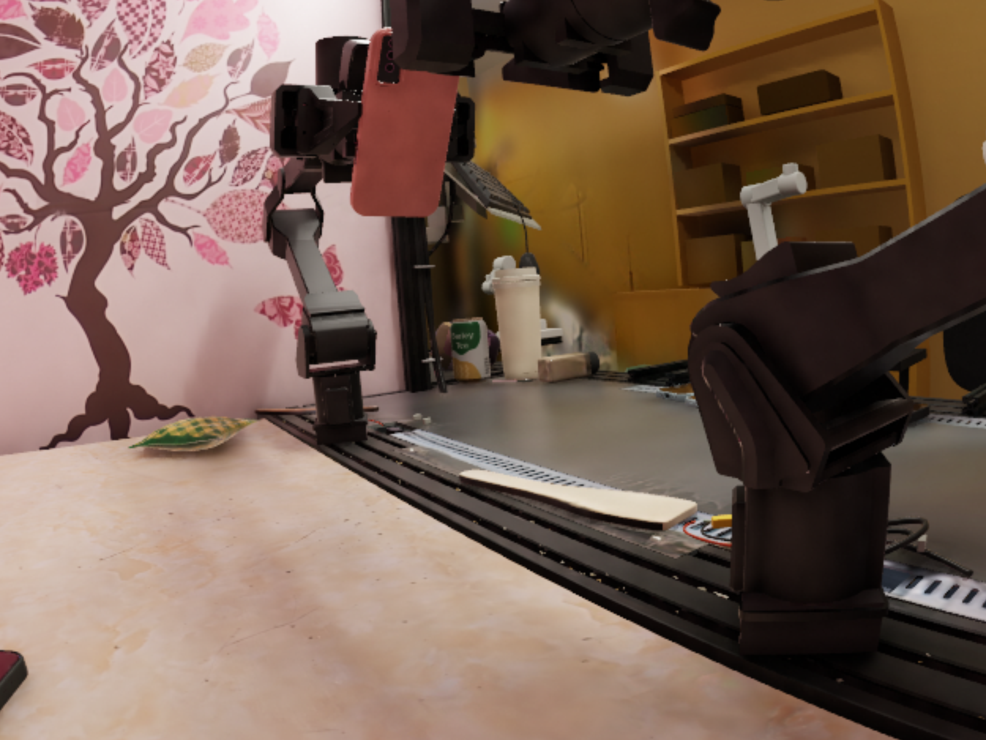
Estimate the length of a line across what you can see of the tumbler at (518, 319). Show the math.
True size ≈ 15.6 cm
Opposite edges: (516, 287), (522, 376)
Apparent size = √((522 - 516)² + (376 - 287)²) = 89 px
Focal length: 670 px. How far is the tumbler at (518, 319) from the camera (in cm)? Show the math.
Distance = focal length · true size / apparent size = 670 · 15.6 / 89 = 117.4 cm
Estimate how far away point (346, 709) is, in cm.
24.3
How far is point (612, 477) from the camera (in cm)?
54.1
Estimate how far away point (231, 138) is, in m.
1.013
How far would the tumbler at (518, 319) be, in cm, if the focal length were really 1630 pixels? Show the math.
Distance = focal length · true size / apparent size = 1630 · 15.6 / 89 = 285.7 cm
